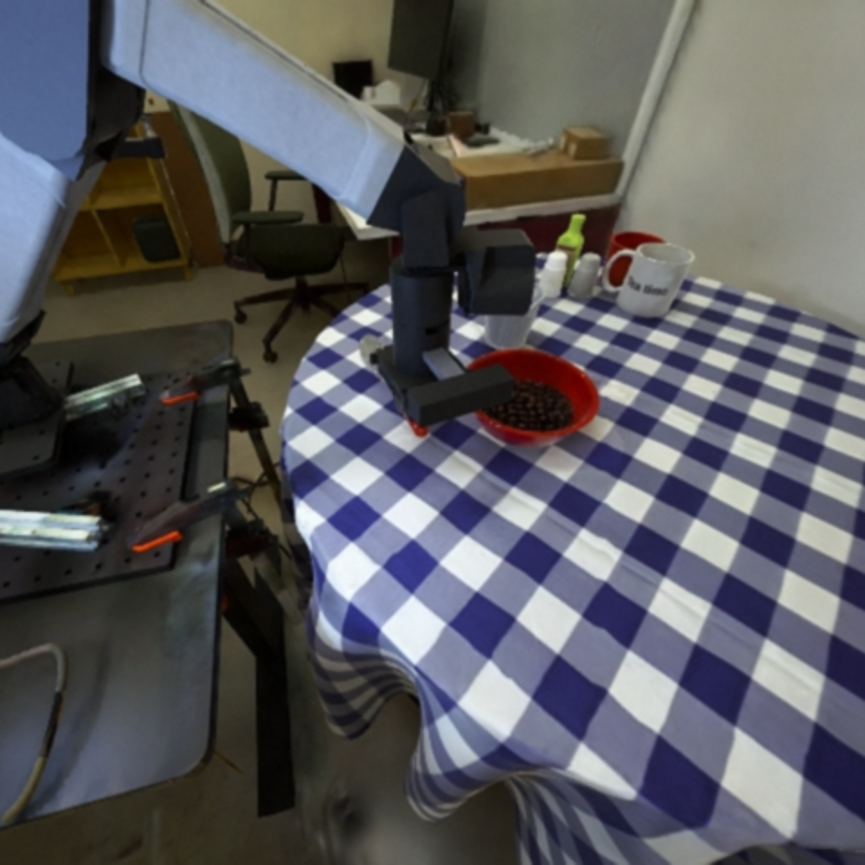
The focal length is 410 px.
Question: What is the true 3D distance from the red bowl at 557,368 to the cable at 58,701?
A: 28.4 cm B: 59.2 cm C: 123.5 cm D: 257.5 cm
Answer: B

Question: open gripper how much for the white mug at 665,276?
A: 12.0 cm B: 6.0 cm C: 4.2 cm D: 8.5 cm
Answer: A

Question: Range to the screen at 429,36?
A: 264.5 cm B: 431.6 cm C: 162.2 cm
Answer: C

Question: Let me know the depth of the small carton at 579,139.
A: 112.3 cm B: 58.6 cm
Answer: A

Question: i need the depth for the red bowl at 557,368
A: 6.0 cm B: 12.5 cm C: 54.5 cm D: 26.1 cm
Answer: C

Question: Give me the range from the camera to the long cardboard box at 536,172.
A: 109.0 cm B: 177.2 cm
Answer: A

